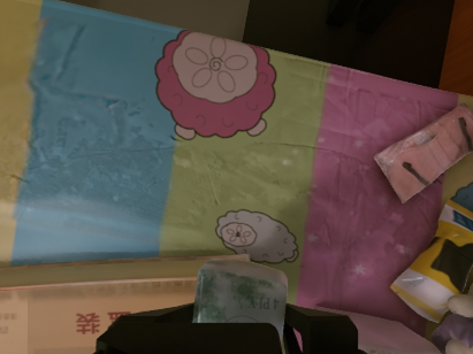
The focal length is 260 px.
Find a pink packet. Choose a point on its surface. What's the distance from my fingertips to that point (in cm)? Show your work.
Where the fingertips would meet: at (239, 312), depth ≈ 18.3 cm
Pink packet: at (421, 153), depth ≈ 23.4 cm
Forward = object depth - fingertip depth = 23.4 - 18.3 = 5.1 cm
Right of the fingertips ≈ 16.2 cm
Down from the fingertips ≈ -11.6 cm
Distance = √(forward² + right² + down²) = √(5.1² + 16.2² + (-11.6)²) = 20.6 cm
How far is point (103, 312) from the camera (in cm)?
23.6
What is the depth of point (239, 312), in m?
0.156
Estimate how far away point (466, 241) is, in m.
0.229
